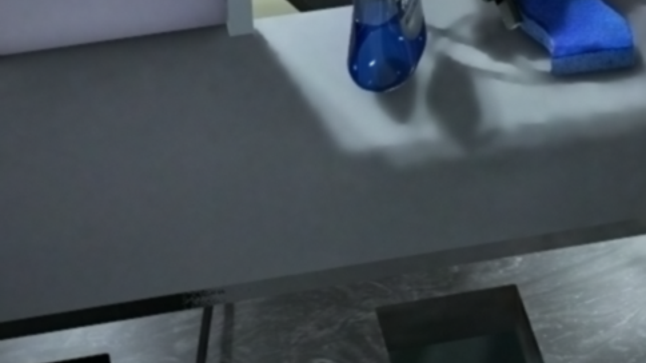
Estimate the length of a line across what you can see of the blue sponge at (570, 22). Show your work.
Physical size: about 8.4 cm
Edges: (521, 29), (621, 16)
Size in the image = sqrt((621 - 521)^2 + (29 - 16)^2) = 101 px
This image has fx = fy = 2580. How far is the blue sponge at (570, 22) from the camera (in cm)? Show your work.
Distance from the camera = focal length * physical size / size in the image = 2580 * 8.4 / 101 = 214.6 cm
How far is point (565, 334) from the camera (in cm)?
253.7
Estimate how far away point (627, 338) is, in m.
2.533
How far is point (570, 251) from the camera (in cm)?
263.1
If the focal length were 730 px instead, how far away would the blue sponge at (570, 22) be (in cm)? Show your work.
Distance from the camera = focal length * physical size / size in the image = 730 * 8.4 / 101 = 60.7 cm
